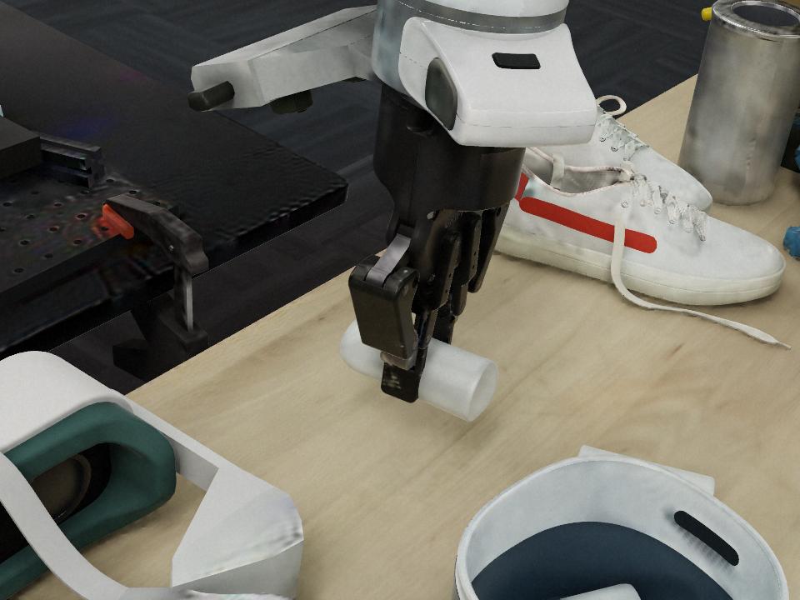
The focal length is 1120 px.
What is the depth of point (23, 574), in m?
0.538
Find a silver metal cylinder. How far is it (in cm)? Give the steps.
Location: (732, 115)
Endpoints: (694, 89), (795, 112)
Size in pixels = √((795 − 694)² + (112 − 89)²) = 104 px
Actual size ≈ 8.8 cm
Depth = focal length × actual size ÷ size in pixels = 1120 × 8.8 ÷ 104 = 94.8 cm
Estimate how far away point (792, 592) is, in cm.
61.8
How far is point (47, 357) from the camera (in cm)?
56.5
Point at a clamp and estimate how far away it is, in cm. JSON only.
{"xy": [184, 338], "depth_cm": 82.5}
